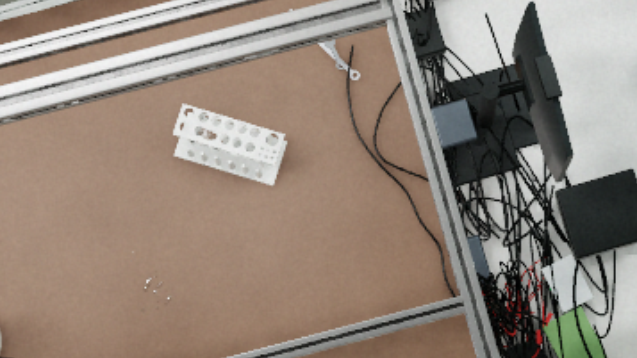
Measured along its longest side, the white test tube rack at column 250, row 155 is about 0.8 ft.
